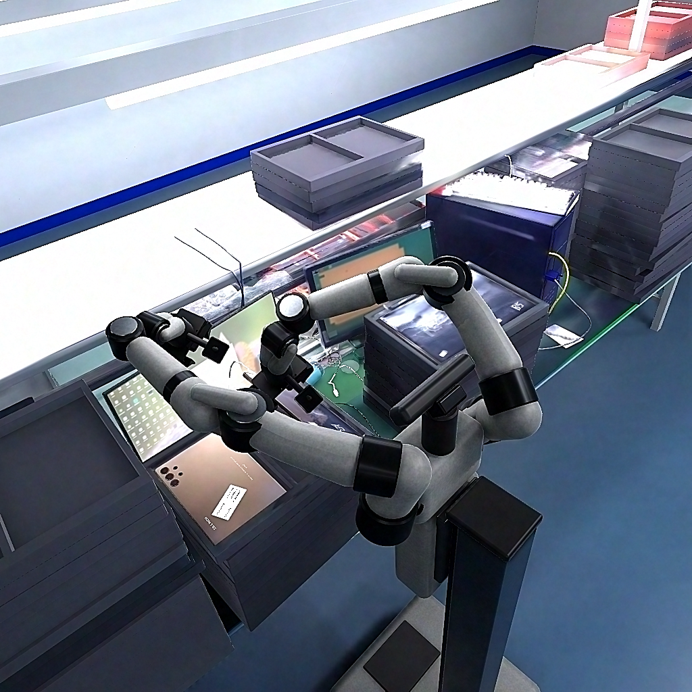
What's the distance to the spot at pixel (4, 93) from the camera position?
approximately 2.5 ft

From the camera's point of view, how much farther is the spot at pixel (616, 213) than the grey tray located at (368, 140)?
approximately 0.9 ft

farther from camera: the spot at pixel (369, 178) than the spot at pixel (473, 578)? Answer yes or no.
yes

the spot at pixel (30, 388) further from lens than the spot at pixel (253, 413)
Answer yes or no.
yes

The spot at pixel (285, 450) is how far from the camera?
approximately 2.8 ft

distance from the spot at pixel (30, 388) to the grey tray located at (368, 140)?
approximately 4.5 ft

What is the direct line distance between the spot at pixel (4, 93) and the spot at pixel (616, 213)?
approximately 6.2 ft

